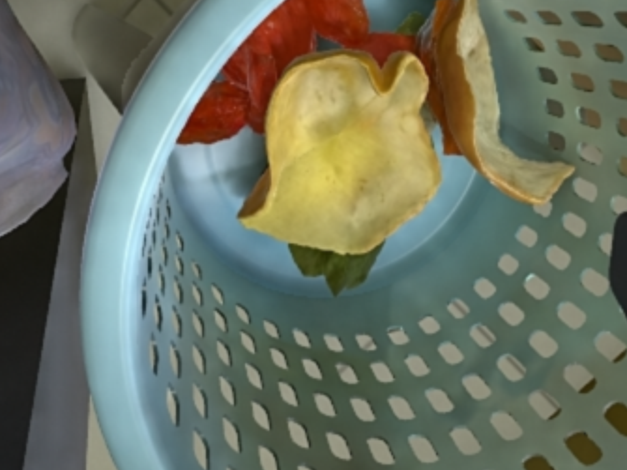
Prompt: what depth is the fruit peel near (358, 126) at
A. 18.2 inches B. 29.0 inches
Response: A.

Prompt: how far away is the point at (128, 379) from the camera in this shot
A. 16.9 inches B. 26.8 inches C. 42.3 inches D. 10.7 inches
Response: D.

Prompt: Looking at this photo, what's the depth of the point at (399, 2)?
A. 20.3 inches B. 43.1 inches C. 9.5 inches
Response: A.

